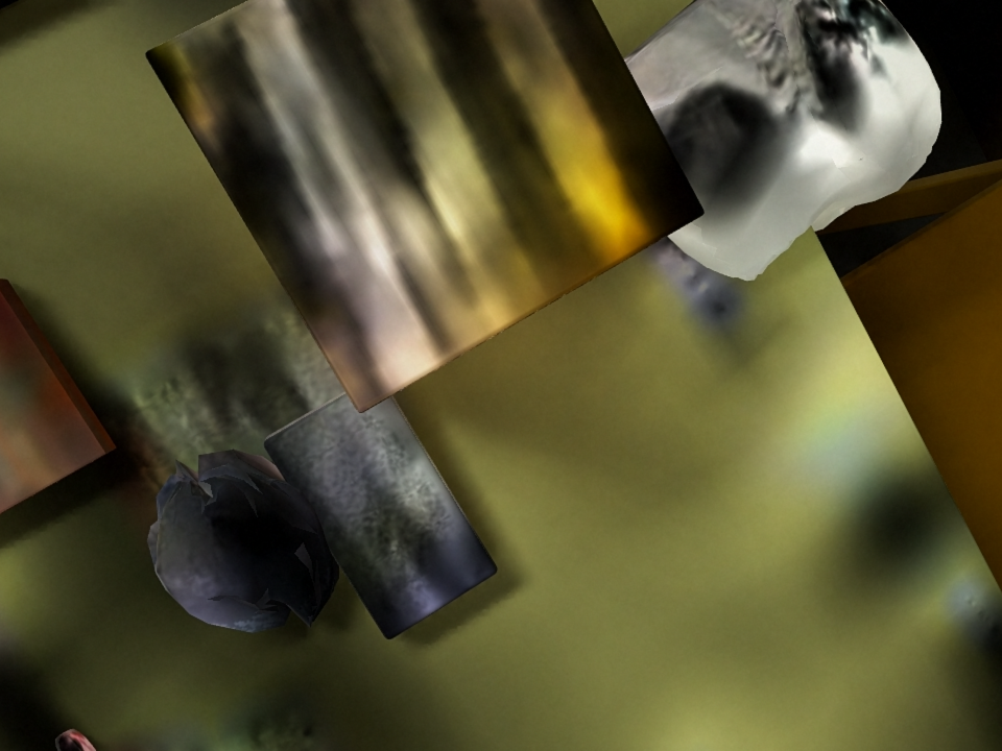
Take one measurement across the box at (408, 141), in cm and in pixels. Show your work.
Physical size ≈ 18.7 cm
Edges: (251, 233), (606, 27)
Apparent size = √((606 − 251)² + (233 − 27)²) = 410 px
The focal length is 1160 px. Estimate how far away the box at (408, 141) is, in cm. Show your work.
Depth = focal length × physical size / apparent size = 1160 × 18.7 / 410 = 52.9 cm
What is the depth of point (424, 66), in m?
0.52
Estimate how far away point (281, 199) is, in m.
0.51
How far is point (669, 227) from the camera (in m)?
0.55
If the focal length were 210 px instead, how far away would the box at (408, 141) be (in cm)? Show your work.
Depth = focal length × physical size / apparent size = 210 × 18.7 / 410 = 9.6 cm
